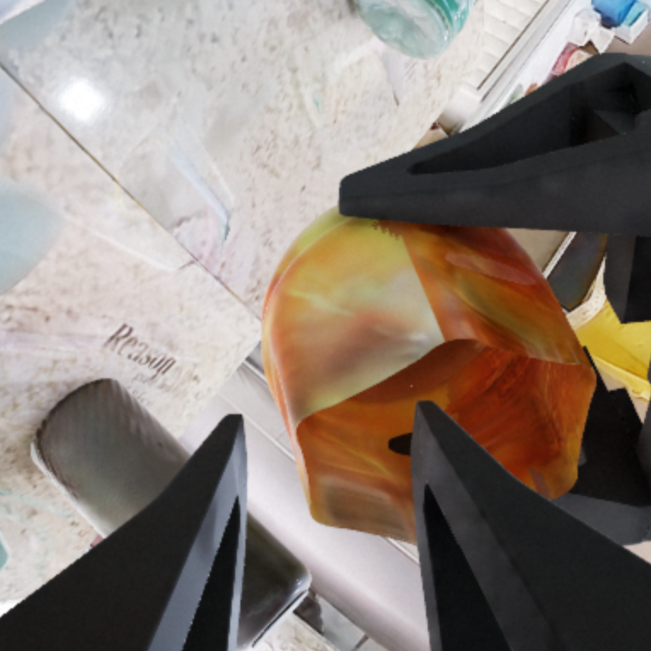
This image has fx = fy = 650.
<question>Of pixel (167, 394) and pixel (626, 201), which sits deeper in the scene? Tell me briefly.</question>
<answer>Comparing pixel (626, 201) and pixel (167, 394), the more distant object is pixel (167, 394).</answer>
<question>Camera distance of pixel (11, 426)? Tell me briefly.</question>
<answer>The z-distance from the camera to pixel (11, 426) is 0.341 meters.</answer>
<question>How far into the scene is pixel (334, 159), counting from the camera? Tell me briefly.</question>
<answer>Pixel (334, 159) has a depth from the camera of 0.461 meters.</answer>
